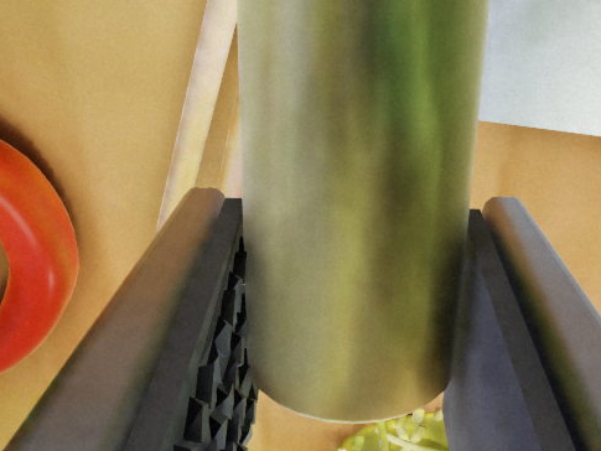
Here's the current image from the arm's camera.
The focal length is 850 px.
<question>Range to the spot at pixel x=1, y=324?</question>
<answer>Looks like 0.213 meters.</answer>
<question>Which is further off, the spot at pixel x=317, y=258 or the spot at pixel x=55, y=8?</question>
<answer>I'd go with the spot at pixel x=55, y=8.</answer>
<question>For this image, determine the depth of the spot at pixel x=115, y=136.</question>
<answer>It's about 0.194 meters away.</answer>
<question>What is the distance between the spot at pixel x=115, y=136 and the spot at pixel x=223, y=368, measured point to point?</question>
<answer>Around 0.132 meters, point to point.</answer>
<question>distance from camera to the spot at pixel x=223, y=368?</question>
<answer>Approximately 0.071 meters.</answer>
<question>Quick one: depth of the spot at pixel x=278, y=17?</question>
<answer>It's 0.066 meters away.</answer>
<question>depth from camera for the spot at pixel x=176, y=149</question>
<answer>I'd say 0.188 meters.</answer>
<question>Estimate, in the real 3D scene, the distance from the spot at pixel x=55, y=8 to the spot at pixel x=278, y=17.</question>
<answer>Looks like 0.128 meters.</answer>
